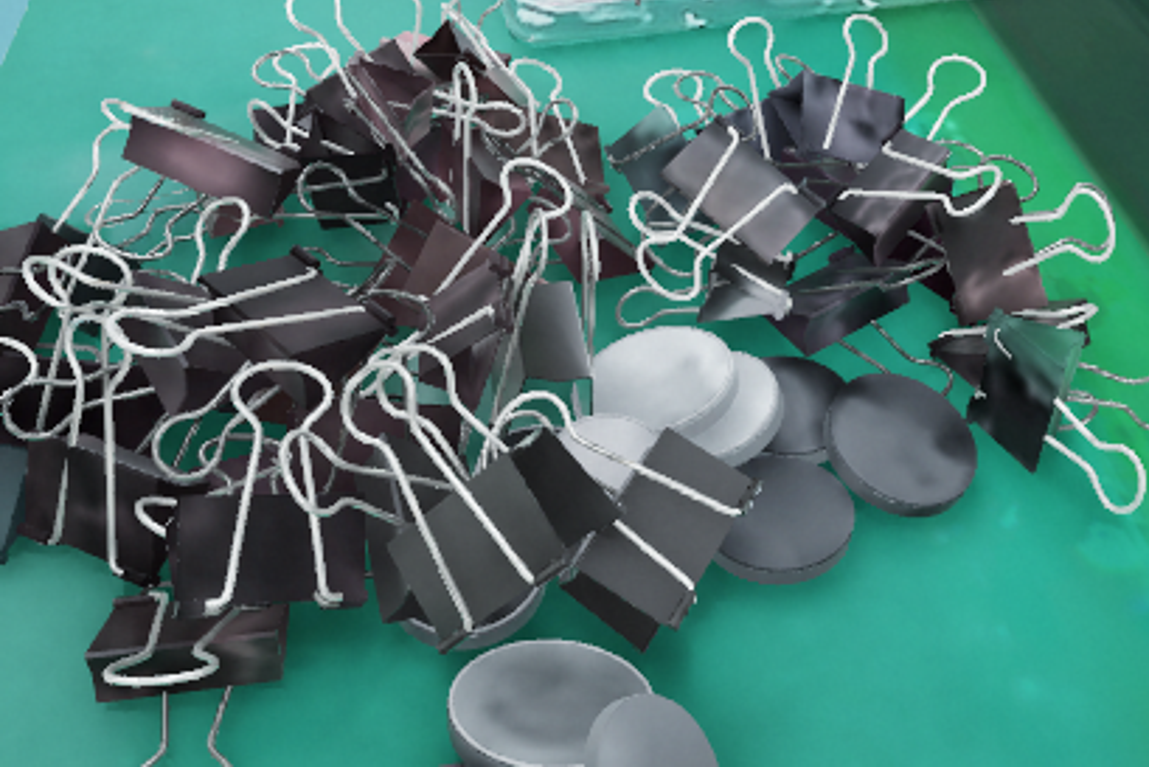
- Does the disc at (877, 420) have a width larger than 0.02 m? (Y/N)
- Y
- How far away from the viewer does the black binder clip at (523, 512) sit?
- 0.266 m
- From the camera, how far is the disc at (877, 420)?
- 0.351 m
- Determine the distance from the black binder clip at (523, 512) to the disc at (877, 420).
- 0.119 m
